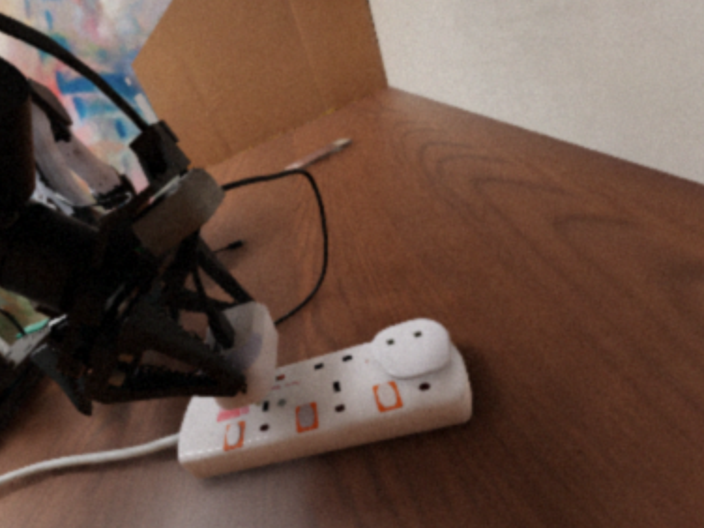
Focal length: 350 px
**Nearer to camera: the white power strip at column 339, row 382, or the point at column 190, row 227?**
The point at column 190, row 227

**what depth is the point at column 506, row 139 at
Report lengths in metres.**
0.559 metres

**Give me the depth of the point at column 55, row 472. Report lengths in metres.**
0.261 metres

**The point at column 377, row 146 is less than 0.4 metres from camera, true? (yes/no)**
No

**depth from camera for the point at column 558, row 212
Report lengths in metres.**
0.381 metres

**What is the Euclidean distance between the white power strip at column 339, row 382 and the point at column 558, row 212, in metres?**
0.270 metres

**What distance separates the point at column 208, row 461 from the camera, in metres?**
0.221 metres

